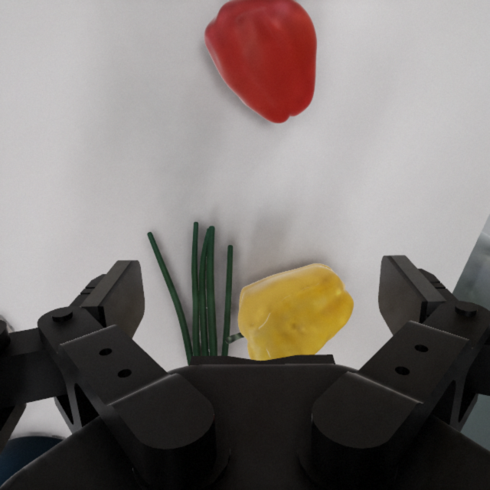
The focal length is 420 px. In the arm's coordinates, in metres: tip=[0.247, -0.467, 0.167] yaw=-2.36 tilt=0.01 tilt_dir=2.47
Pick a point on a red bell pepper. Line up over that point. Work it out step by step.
Red bell pepper: at (262, 31)
Spot straight below the gripper: (257, 177)
Offset right in the image ≈ 0.005 m
Offset up in the image ≈ 0.097 m
Image right, in the arm's axes = (cos(yaw), sin(yaw)) = (cos(-2.36), sin(-2.36)) = (-0.710, -0.704)
Image up, in the arm's axes = (-sin(yaw), cos(yaw)) = (0.704, -0.710)
Move = offset right * image right + offset up * image up = 0.005 * (-0.710, -0.704) + 0.097 * (0.704, -0.710) = (0.065, -0.072) m
New position = tip + move = (0.247, -0.467) + (0.065, -0.072) = (0.312, -0.539) m
Length of the move = sqrt(0.065^2 + (-0.072)^2) = 0.097 m
Lined up before moving (within 0.02 m)? 0.097 >= 0.02, so no
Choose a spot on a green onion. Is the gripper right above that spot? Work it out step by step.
Green onion: at (211, 323)
Spot straight below the gripper: (257, 177)
Offset right in the image ≈ -0.042 m
Offset up in the image ≈ -0.122 m
Image right, in the arm's axes = (cos(yaw), sin(yaw)) = (cos(-2.36), sin(-2.36)) = (-0.710, -0.704)
Image up, in the arm's axes = (-sin(yaw), cos(yaw)) = (0.704, -0.710)
Move = offset right * image right + offset up * image up = -0.042 * (-0.710, -0.704) + (-0.122) * (0.704, -0.710) = (-0.056, 0.116) m
New position = tip + move = (0.247, -0.467) + (-0.056, 0.116) = (0.191, -0.351) m
Length of the move = sqrt((-0.056)^2 + 0.116^2) = 0.129 m
Lined up (within 0.02 m)? 0.129 >= 0.02, so no
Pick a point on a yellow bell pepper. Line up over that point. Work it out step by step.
Yellow bell pepper: at (289, 302)
Spot straight below the gripper: (257, 177)
Offset right in the image ≈ 0.020 m
Offset up in the image ≈ -0.079 m
Image right, in the arm's axes = (cos(yaw), sin(yaw)) = (cos(-2.36), sin(-2.36)) = (-0.710, -0.704)
Image up, in the arm's axes = (-sin(yaw), cos(yaw)) = (0.704, -0.710)
Move = offset right * image right + offset up * image up = 0.020 * (-0.710, -0.704) + (-0.079) * (0.704, -0.710) = (-0.070, 0.042) m
New position = tip + move = (0.247, -0.467) + (-0.070, 0.042) = (0.177, -0.425) m
Length of the move = sqrt((-0.070)^2 + 0.042^2) = 0.082 m
Lined up before moving (within 0.02 m)? 0.082 >= 0.02, so no
